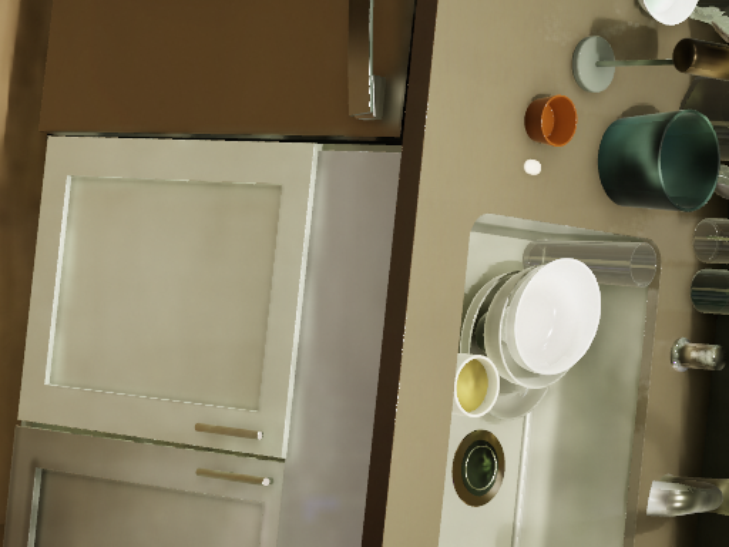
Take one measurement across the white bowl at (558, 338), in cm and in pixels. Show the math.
True span ≈ 16.8 cm
Edges: (523, 367), (586, 265)
Span in pixels = √((586 − 523)² + (367 − 265)²) = 120 px
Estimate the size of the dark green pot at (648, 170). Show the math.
True span ≈ 16.3 cm
Edges: (598, 160), (720, 160)
Span in pixels = 720 − 598 = 122 px
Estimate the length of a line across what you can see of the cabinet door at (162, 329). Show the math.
True span ≈ 41.6 cm
Edges: (150, 438), (185, 139)
Span in pixels = √((185 − 150)² + (438 − 139)²) = 301 px
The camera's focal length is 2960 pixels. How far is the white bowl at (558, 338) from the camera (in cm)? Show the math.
Distance from the camera = focal length × true span ÷ span in pixels = 2960 × 16.8 ÷ 120 = 414.4 cm
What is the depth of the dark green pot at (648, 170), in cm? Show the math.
Distance from the camera = focal length × true span ÷ span in pixels = 2960 × 16.3 ÷ 122 = 395.5 cm
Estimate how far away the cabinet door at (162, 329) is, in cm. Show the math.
Distance from the camera = focal length × true span ÷ span in pixels = 2960 × 41.6 ÷ 301 = 409.1 cm
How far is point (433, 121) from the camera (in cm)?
375.1
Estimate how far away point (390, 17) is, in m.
3.839
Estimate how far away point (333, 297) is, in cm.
385.3
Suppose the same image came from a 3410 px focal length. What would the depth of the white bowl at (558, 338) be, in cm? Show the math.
Distance from the camera = focal length × true span ÷ span in pixels = 3410 × 16.8 ÷ 120 = 477.4 cm
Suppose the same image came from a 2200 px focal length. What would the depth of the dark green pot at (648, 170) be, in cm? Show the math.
Distance from the camera = focal length × true span ÷ span in pixels = 2200 × 16.3 ÷ 122 = 293.9 cm
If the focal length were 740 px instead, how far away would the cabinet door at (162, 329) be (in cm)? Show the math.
Distance from the camera = focal length × true span ÷ span in pixels = 740 × 41.6 ÷ 301 = 102.3 cm
